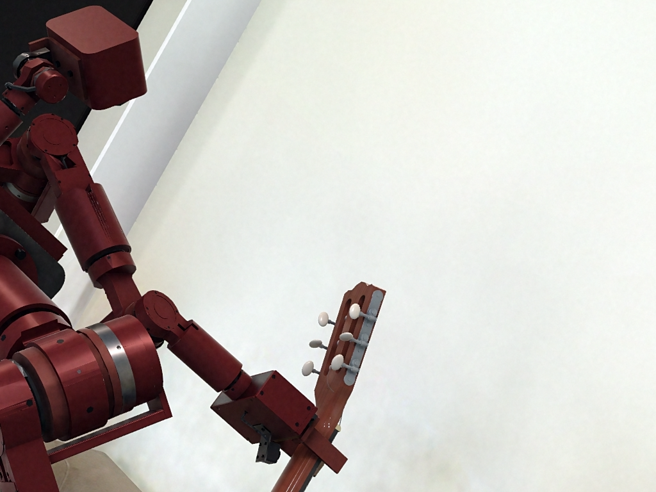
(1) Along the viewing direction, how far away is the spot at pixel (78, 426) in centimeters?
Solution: Looks like 180cm.
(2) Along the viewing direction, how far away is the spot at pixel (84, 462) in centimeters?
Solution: Looks like 324cm.
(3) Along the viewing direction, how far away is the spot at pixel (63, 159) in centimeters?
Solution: Looks like 249cm.
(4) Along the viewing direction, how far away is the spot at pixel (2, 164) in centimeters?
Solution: Looks like 252cm.
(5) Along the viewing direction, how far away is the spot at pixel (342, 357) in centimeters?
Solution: Looks like 244cm.
